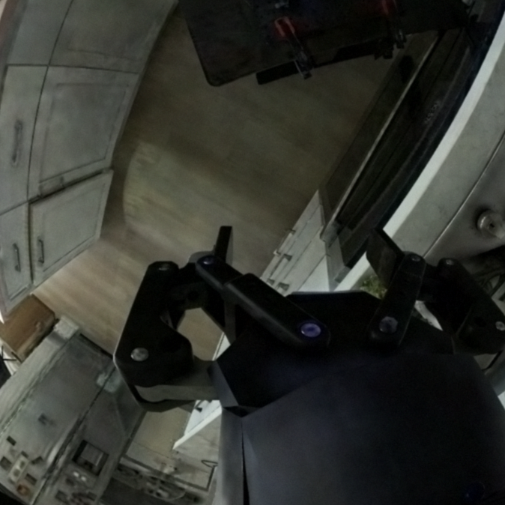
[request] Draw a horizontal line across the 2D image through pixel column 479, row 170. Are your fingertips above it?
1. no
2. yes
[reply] 1
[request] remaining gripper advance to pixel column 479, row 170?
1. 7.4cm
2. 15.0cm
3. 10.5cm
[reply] 2
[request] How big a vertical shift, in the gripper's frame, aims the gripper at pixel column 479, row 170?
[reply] up: 1.7cm
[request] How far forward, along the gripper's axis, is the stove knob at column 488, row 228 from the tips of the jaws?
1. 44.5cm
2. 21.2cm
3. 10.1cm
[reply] 3
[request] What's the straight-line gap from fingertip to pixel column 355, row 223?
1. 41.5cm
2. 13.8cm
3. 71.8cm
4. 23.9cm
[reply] 1
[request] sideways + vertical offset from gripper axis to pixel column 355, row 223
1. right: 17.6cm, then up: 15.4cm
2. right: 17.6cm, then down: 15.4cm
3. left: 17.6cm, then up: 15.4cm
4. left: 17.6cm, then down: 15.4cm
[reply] 2
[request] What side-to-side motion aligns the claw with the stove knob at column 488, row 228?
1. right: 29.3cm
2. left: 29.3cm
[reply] 1
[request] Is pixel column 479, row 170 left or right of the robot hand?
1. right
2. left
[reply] 1
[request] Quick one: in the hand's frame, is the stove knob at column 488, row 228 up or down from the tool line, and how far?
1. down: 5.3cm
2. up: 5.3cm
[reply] 1
